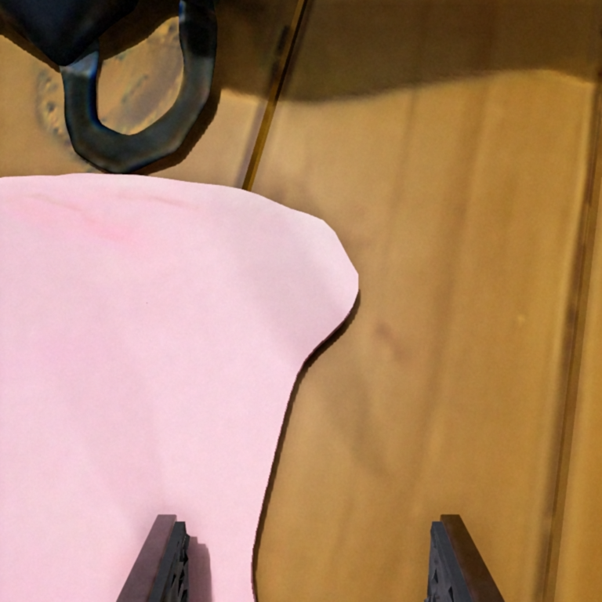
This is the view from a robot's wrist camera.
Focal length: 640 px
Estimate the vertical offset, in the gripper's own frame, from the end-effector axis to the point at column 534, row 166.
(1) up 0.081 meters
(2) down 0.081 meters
1
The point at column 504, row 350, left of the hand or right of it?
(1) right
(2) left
1
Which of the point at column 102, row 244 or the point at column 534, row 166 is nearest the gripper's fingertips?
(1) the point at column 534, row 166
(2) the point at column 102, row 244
2
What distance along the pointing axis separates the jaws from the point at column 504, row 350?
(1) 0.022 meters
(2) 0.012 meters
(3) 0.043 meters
3
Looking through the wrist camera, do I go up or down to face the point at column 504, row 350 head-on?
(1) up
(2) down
1
